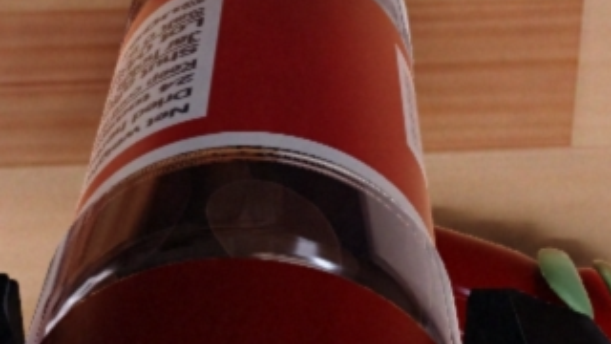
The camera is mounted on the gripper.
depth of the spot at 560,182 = 217 mm
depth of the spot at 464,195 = 218 mm
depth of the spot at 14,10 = 199 mm
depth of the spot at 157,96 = 131 mm
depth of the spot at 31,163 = 213 mm
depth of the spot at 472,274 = 202 mm
